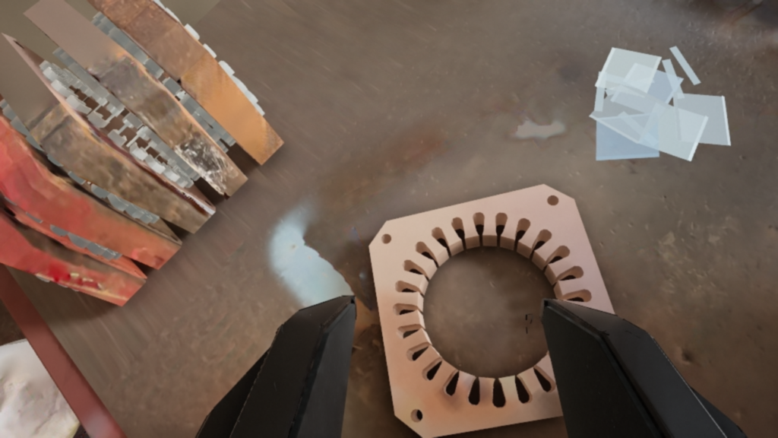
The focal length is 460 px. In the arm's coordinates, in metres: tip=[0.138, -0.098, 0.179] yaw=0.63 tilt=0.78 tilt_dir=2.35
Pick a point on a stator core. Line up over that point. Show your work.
Stator core: at (175, 40)
Spot straight below the gripper: (476, 362)
Error right in the picture ≈ -0.148 m
Error up in the picture ≈ 0.156 m
Picture right, in the arm's axes = (cos(yaw), sin(yaw)) = (cos(0.63), sin(0.63)) = (0.808, 0.589)
Picture up, in the arm's axes = (-sin(yaw), cos(yaw)) = (-0.589, 0.808)
Move = error right × picture right + error up × picture up = -0.148 × (0.808, 0.589) + 0.156 × (-0.589, 0.808) = (-0.211, 0.039) m
Goal = tip + move = (0.138, -0.098) + (-0.211, 0.039) = (-0.073, -0.059) m
Distance to move = √((-0.211)² + 0.039²) = 0.215 m
Lined up already (within 0.02 m)? 0.215 ≥ 0.02, so no
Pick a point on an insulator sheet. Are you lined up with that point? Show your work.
Insulator sheet: at (711, 118)
Spot straight below the gripper: (476, 362)
Error right in the picture ≈ 0.155 m
Error up in the picture ≈ 0.150 m
Picture right, in the arm's axes = (cos(yaw), sin(yaw)) = (cos(0.63), sin(0.63)) = (0.808, 0.589)
Picture up, in the arm's axes = (-sin(yaw), cos(yaw)) = (-0.589, 0.808)
Move = error right × picture right + error up × picture up = 0.155 × (0.808, 0.589) + 0.150 × (-0.589, 0.808) = (0.037, 0.212) m
Goal = tip + move = (0.138, -0.098) + (0.037, 0.212) = (0.175, 0.114) m
Distance to move = √(0.037² + 0.212²) = 0.215 m
Lined up (within 0.02 m)? 0.215 ≥ 0.02, so no
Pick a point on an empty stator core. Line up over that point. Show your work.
Empty stator core: at (415, 391)
Spot straight below the gripper: (476, 362)
Error right in the picture ≈ -0.032 m
Error up in the picture ≈ -0.017 m
Picture right, in the arm's axes = (cos(yaw), sin(yaw)) = (cos(0.63), sin(0.63)) = (0.808, 0.589)
Picture up, in the arm's axes = (-sin(yaw), cos(yaw)) = (-0.589, 0.808)
Move = error right × picture right + error up × picture up = -0.032 × (0.808, 0.589) + (-0.017) × (-0.589, 0.808) = (-0.016, -0.033) m
Goal = tip + move = (0.138, -0.098) + (-0.016, -0.033) = (0.122, -0.131) m
Distance to move = √((-0.016)² + (-0.033)²) = 0.037 m
Lined up already (within 0.02 m)? 0.037 ≥ 0.02, so no
